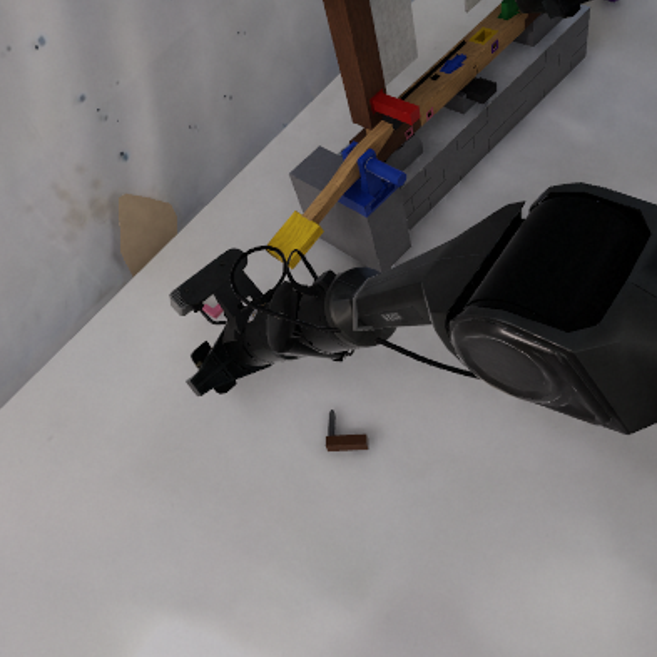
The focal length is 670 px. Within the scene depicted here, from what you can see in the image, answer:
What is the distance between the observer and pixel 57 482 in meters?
0.753

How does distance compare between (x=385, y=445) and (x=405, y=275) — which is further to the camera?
(x=385, y=445)

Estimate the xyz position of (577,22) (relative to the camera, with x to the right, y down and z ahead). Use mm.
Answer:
(314, -390, 874)

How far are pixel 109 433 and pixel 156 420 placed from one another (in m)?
0.060

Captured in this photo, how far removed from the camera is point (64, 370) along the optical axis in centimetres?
84.1

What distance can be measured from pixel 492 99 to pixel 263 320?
1.451 feet

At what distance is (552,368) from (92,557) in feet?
1.871

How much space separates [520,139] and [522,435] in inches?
16.12

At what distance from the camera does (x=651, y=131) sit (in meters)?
0.844

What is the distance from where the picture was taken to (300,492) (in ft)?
2.255

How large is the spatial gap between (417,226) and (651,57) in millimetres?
391

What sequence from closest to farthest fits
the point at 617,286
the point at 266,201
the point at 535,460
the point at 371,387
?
the point at 617,286 < the point at 535,460 < the point at 371,387 < the point at 266,201

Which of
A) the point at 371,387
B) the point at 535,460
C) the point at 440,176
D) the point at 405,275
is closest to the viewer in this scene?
the point at 405,275

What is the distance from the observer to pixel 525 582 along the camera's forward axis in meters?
0.604

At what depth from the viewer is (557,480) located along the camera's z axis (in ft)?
2.113

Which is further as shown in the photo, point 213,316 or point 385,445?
point 213,316

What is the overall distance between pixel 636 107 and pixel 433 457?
525mm

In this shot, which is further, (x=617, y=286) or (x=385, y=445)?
(x=385, y=445)

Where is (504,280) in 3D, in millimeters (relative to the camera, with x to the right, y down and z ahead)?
(79, -23, 316)

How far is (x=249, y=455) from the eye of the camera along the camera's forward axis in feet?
2.365

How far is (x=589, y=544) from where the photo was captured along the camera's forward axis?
2.003 feet

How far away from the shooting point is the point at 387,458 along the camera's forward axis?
688 millimetres

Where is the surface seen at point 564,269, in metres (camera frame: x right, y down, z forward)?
(0.103, -0.026, 0.310)
